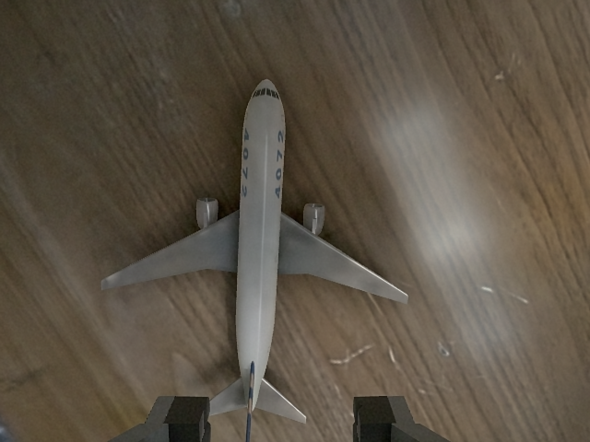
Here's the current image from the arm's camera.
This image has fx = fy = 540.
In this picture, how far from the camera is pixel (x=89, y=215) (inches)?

The depth is 9.2 inches.

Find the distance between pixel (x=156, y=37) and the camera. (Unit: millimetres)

Close to 217 millimetres.

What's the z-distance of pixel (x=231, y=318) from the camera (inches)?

I'd estimate 9.8 inches.

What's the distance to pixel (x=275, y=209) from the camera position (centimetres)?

It's roughly 21.4 centimetres from the lens.

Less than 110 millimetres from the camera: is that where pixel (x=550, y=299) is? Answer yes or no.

no

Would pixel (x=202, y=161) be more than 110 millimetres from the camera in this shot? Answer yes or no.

yes

